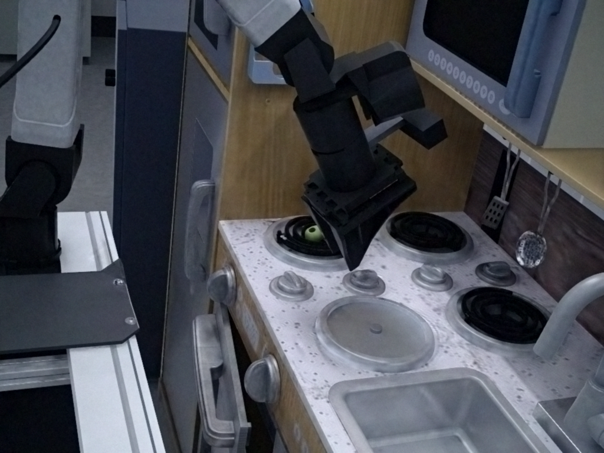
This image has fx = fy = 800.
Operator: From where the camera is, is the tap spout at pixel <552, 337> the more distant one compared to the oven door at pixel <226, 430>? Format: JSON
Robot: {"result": false}
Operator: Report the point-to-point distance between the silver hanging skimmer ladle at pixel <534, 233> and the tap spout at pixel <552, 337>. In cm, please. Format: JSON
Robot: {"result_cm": 30.4}
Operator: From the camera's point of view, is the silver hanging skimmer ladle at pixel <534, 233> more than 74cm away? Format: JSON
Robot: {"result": true}
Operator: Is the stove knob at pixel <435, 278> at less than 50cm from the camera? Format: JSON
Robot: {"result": false}
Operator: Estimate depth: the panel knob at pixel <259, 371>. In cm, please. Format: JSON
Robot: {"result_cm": 88.5}
